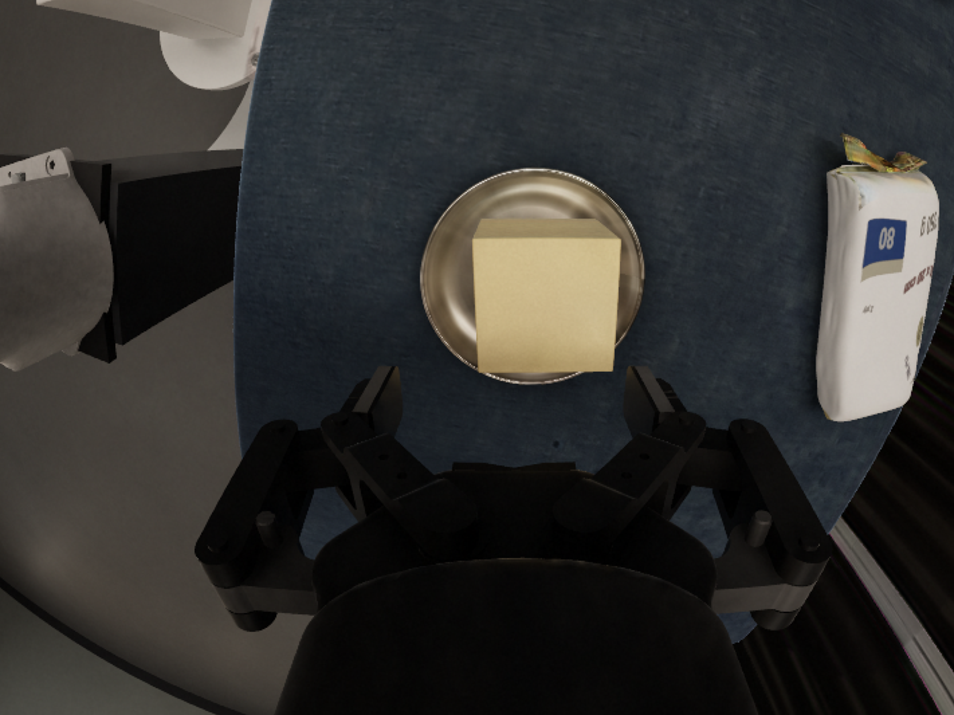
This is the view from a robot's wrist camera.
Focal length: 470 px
### Which is closer to the gripper's fingertips, the spot at (584, 26) or the yellow cube seen at (573, 305)?
the yellow cube seen at (573, 305)

### Measure how far the spot at (671, 48) is from the gripper's fingertips.
roughly 224 mm

### Which horizontal and vertical shift centers the end effector on the spot at (617, 141)?
right 64 mm and up 96 mm

